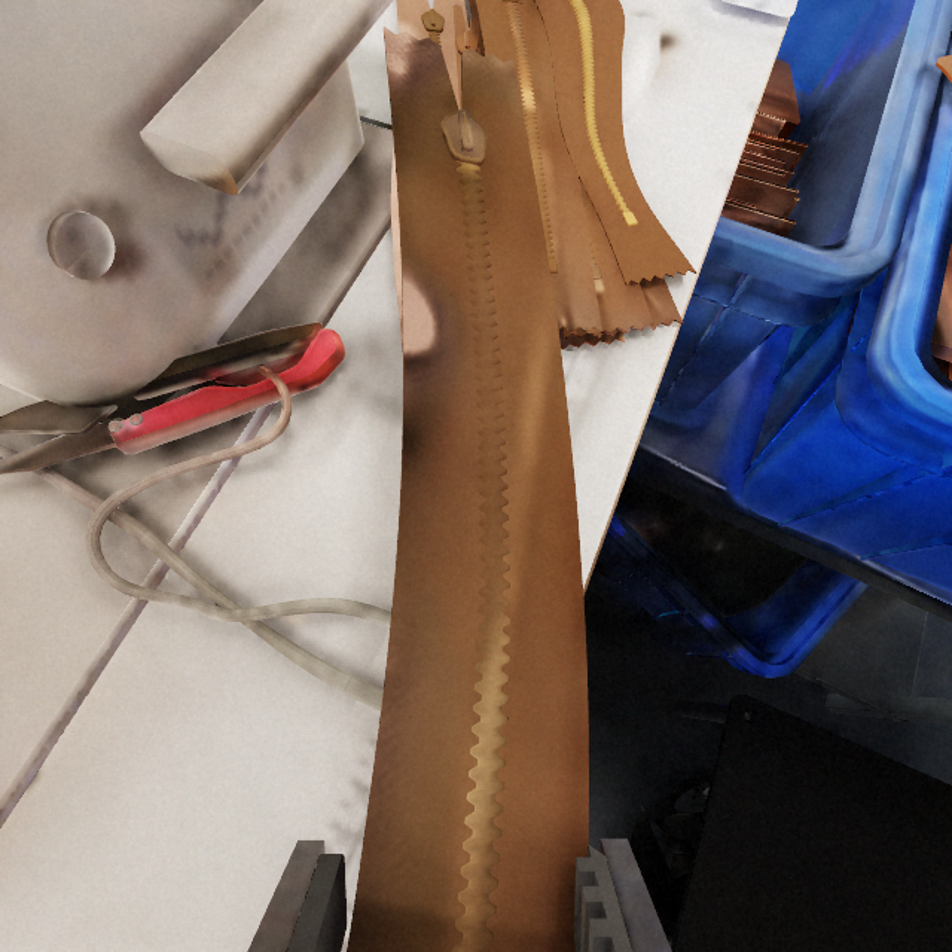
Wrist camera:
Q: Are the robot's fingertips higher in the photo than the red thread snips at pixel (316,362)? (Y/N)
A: N
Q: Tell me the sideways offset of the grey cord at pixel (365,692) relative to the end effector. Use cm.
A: left by 2.6
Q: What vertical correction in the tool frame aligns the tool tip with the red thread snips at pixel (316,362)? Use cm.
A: up by 7.6
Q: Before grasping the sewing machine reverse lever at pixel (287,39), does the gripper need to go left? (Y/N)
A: Y
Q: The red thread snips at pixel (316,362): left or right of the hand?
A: left
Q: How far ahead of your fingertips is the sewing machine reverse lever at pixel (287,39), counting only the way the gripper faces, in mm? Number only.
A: 74
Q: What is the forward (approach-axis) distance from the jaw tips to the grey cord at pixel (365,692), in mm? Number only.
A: 60
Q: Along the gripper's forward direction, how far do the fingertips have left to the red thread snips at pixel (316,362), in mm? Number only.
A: 105
